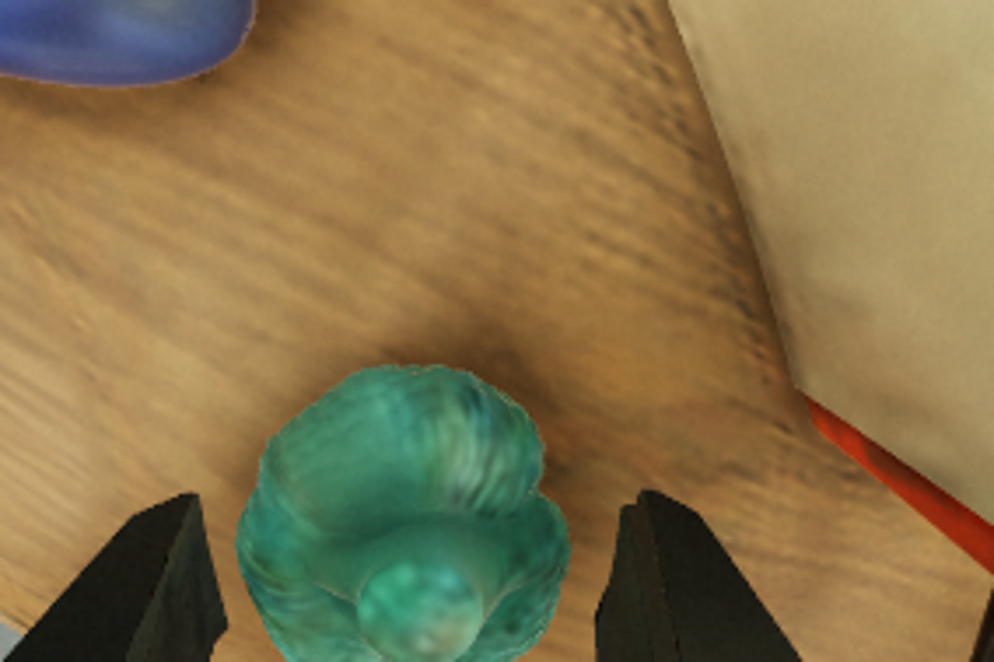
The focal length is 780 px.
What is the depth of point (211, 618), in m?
0.099
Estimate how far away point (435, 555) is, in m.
0.086
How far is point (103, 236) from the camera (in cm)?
11.9
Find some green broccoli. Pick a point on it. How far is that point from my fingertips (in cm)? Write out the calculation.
Where the fingertips would meet: pixel (405, 556), depth ~ 10.2 cm
Green broccoli: pixel (369, 488), depth ~ 10.0 cm
Forward = object depth - fingertip depth = 10.0 - 10.2 = -0.2 cm
Right of the fingertips ~ -0.5 cm
Down from the fingertips ~ -1.0 cm
Straight-line distance = sqrt(forward**2 + right**2 + down**2) = sqrt((-0.2)**2 + (-0.5)**2 + (-1.0)**2) = 1.1 cm
